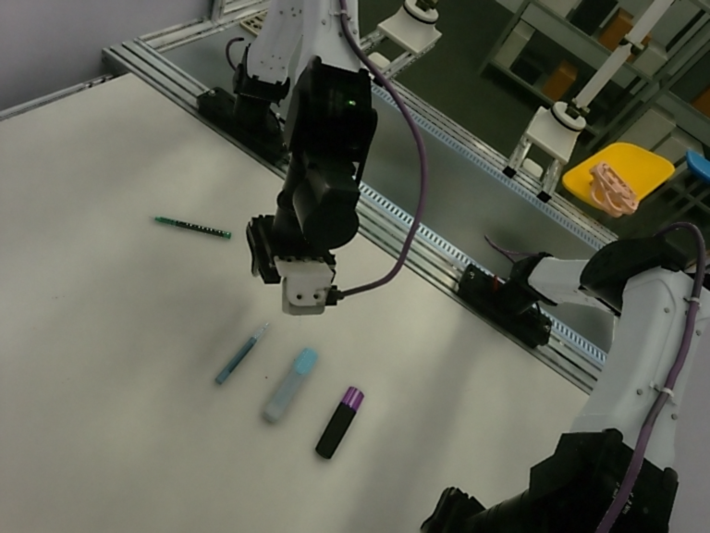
Q1. is the green pen seen at [227, 235] behind the light blue highlighter seen at [282, 400] depth-wise
Write 1 for yes and 0 for no.
A1. 1

Q2. Checking: how far is pixel [575, 268] from my camera right now (inches)? Tell me briefly.
A2. 24.4in or so.

Q3. What's the range from the camera to the black highlighter seen at [324, 446] (inches)? Tell me briefly.
A3. 23.1in.

